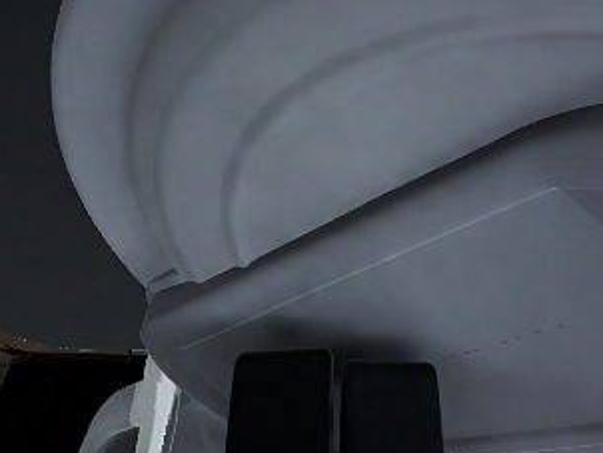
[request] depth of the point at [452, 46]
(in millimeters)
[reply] 70 millimetres.
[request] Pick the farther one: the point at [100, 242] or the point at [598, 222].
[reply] The point at [100, 242].
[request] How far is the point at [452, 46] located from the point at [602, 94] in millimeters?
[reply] 9 millimetres.
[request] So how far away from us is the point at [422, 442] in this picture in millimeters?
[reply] 89 millimetres.
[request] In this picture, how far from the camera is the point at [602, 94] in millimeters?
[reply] 70 millimetres.
